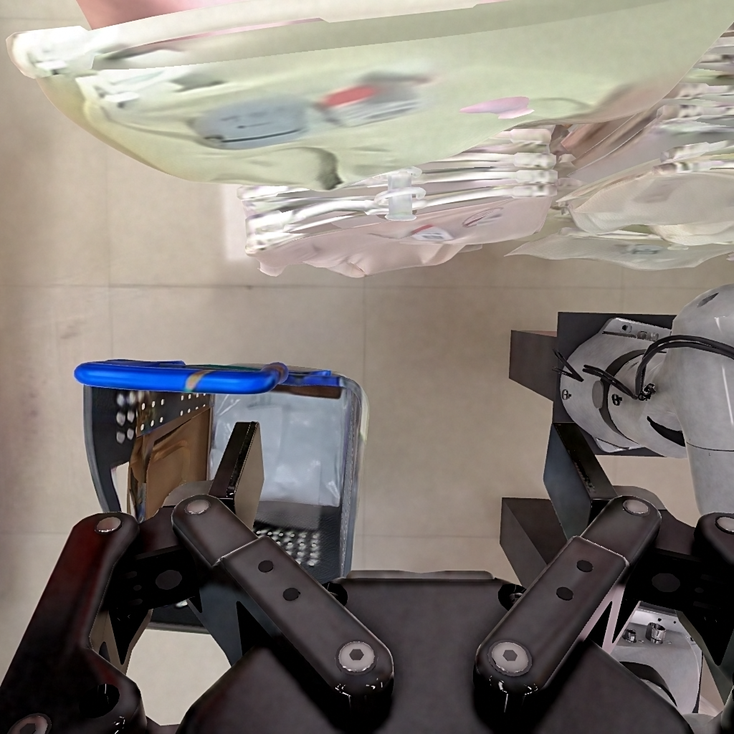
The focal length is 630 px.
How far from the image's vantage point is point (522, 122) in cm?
44.4

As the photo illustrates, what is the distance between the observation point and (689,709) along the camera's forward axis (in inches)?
33.17

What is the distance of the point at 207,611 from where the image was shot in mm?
139

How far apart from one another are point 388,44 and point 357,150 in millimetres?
171

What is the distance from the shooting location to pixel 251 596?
0.378ft

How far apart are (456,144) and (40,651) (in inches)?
16.01

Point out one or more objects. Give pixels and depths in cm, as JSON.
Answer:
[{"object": "brown package", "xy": [175, 466], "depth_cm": 113.6}, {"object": "pale green garment", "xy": [237, 107], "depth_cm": 27.9}]

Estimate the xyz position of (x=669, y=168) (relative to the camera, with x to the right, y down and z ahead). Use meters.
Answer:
(0.265, -0.173, 0.549)

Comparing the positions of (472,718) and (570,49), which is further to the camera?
(570,49)

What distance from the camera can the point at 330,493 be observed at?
1.405m

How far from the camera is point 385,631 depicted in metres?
0.115

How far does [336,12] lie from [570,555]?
193 mm

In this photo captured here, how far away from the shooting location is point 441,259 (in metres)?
0.817

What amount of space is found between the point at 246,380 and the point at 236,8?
48.9cm

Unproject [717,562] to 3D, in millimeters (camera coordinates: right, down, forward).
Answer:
(73, 41, 131)

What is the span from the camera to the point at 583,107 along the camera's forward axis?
382mm

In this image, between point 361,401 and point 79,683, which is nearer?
point 79,683
